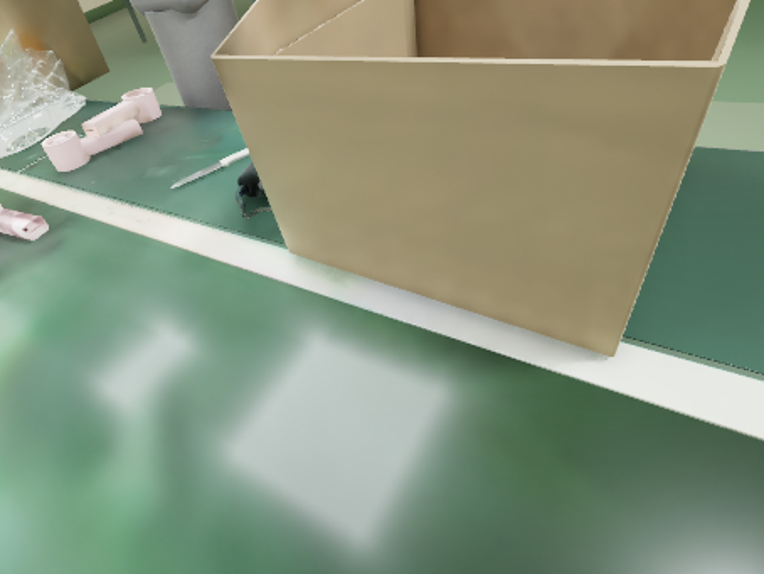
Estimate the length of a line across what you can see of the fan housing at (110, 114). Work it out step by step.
Actual size ≈ 15.1 cm
Edge pixels: (82, 123), (158, 101)
Size in pixels = sqrt((158 - 82)^2 + (123 - 101)^2) = 79 px
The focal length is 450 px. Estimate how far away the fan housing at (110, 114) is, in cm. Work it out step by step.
Distance from the camera = focal length * actual size / size in pixels = 450 * 15.1 / 79 = 86.0 cm
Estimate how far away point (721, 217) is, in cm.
41.1
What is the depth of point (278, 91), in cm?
33.8
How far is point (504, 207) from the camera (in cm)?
29.5
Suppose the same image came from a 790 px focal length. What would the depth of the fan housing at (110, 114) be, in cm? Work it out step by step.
Distance from the camera = focal length * actual size / size in pixels = 790 * 15.1 / 79 = 151.0 cm
